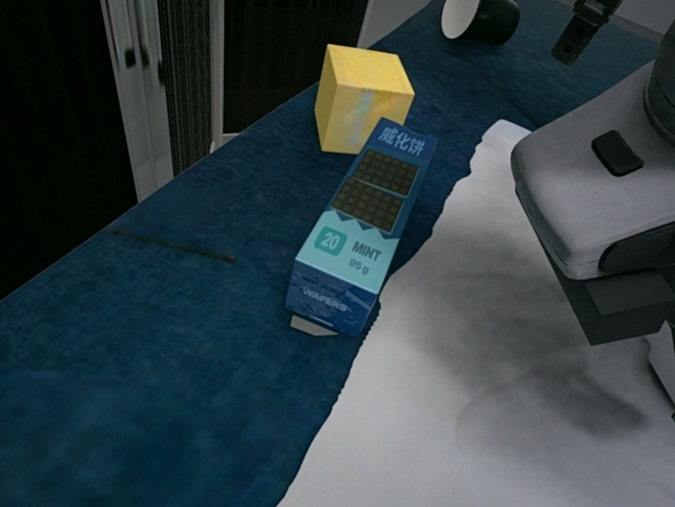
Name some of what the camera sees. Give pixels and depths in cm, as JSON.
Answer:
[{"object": "yellow cube", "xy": [347, 94], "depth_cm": 38.0}, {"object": "black cup", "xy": [498, 27], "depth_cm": 65.1}, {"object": "blue cookie box", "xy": [324, 291], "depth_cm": 27.1}]

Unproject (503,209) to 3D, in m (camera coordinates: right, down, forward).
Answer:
(0.157, -0.041, 0.415)

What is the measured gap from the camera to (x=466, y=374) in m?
0.285

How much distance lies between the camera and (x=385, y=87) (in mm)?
385

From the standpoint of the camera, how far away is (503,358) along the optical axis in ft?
0.984

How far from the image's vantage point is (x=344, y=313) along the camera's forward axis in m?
0.279

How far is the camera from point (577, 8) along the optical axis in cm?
32.4

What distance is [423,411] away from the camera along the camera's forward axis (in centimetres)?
26.5

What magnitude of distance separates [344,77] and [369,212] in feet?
0.486

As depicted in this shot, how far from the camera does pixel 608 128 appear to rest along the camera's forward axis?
16.4cm

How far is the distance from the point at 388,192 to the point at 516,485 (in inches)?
7.90

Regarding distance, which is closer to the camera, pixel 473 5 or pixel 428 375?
pixel 428 375

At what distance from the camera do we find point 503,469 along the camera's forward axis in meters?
0.254

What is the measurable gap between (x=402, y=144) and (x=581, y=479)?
264mm

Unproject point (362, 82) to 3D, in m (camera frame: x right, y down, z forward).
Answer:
(0.022, -0.147, 0.382)

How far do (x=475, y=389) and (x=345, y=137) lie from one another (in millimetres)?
250

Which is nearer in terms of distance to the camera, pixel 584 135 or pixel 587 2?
pixel 584 135
